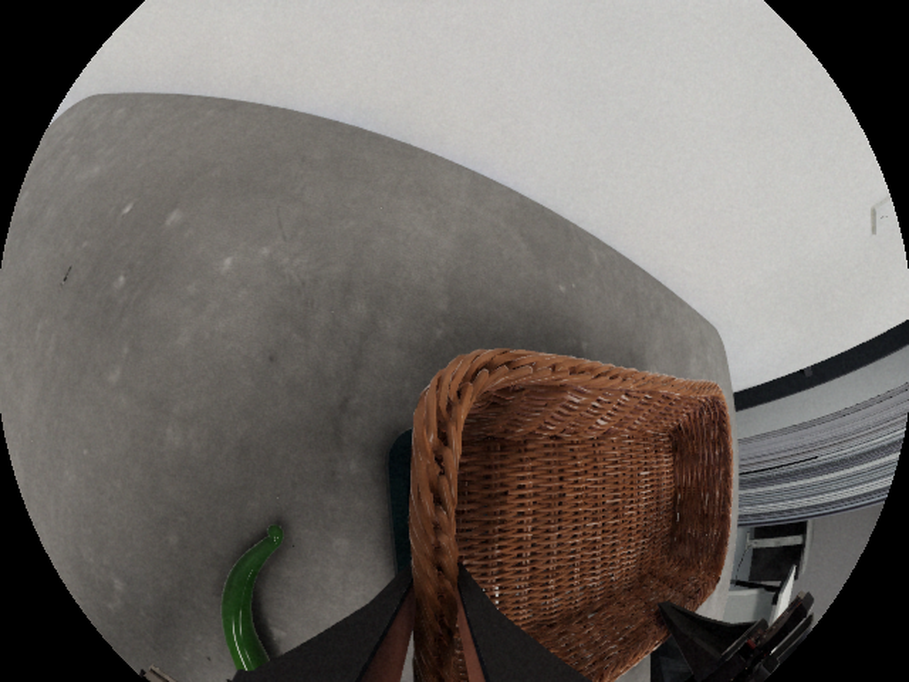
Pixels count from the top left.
Which way is the green chili pepper from the gripper, left or right?
(A) right
(B) left
B
Compute the distance along the gripper's forward axis from the finger tips to the green chili pepper.
0.3 inches.
